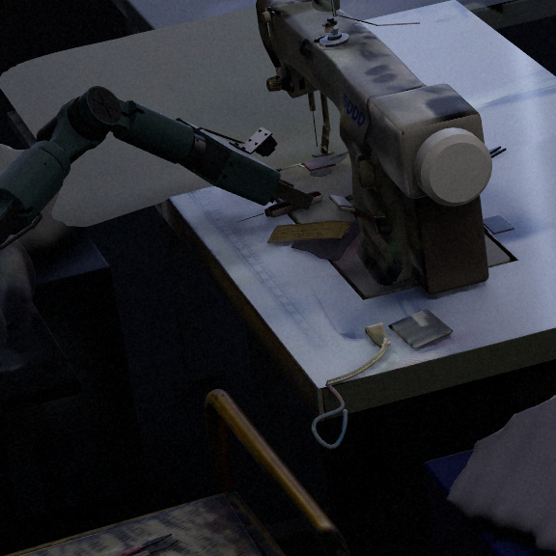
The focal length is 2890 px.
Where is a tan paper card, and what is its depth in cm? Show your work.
Position in the image: (321, 232)
Endpoints: (271, 233), (350, 229)
Apparent size = sqrt((350 - 271)^2 + (233 - 229)^2) = 79 px
Physical size ≈ 9.3 cm
Depth = focal length * physical size / apparent size = 2890 * 9.3 / 79 = 340.2 cm
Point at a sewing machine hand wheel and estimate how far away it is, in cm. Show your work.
Position in the image: (453, 174)
Endpoints: (426, 140), (480, 193)
Apparent size = sqrt((480 - 426)^2 + (193 - 140)^2) = 76 px
Physical size ≈ 8.1 cm
Depth = focal length * physical size / apparent size = 2890 * 8.1 / 76 = 308.0 cm
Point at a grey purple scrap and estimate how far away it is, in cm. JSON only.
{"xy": [322, 251], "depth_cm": 329.1}
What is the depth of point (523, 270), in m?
3.181
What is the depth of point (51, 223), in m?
4.300
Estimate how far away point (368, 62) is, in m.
3.240
